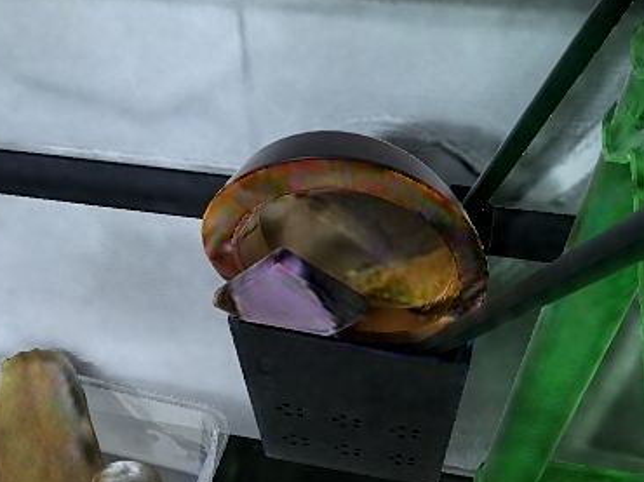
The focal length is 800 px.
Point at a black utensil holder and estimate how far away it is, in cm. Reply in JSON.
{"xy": [301, 418], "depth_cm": 31.2}
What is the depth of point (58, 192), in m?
0.328
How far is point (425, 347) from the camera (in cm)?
25.0
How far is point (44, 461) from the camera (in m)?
0.425
